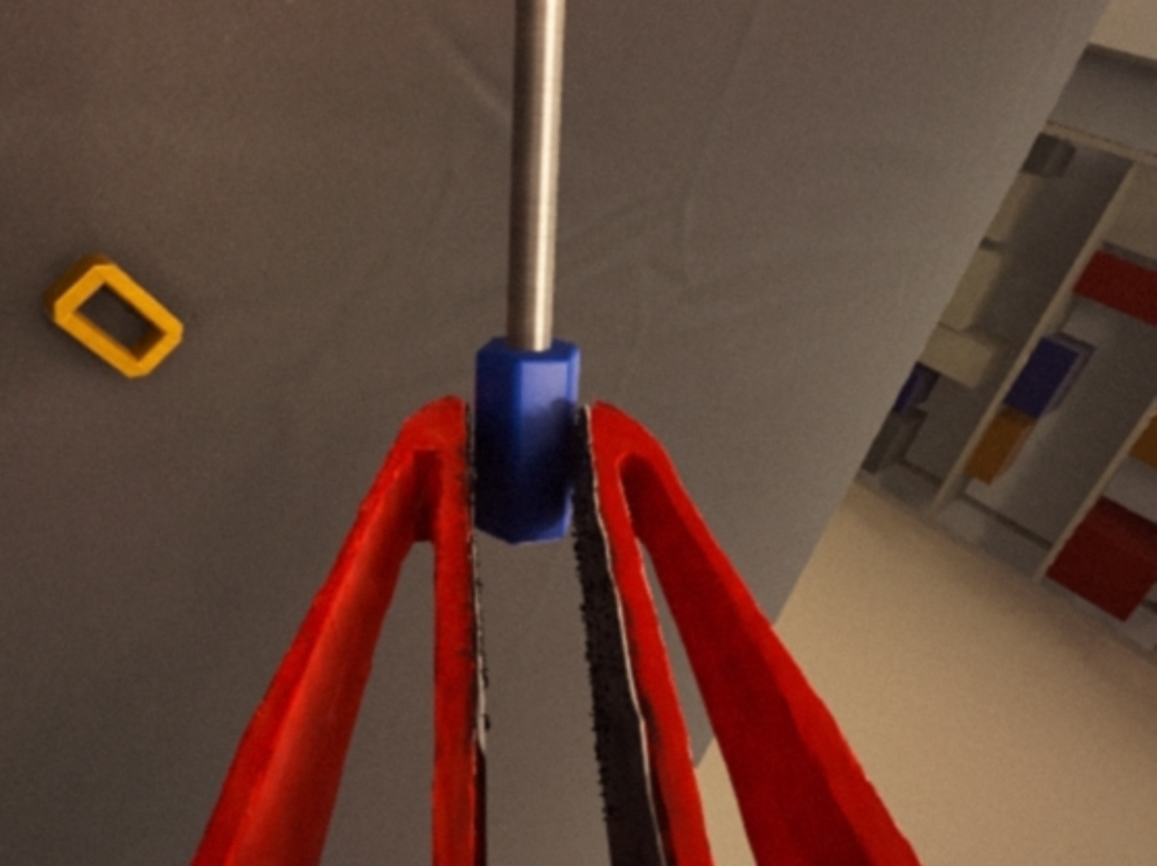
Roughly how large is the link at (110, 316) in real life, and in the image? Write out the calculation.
True size ≈ 3.0 cm
Edge pixels: (62, 274), (159, 359)
Size in pixels = √((159 - 62)² + (359 - 274)²) = 129 px
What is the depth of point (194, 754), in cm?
30.4
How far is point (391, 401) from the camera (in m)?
0.283
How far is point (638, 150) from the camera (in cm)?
30.9
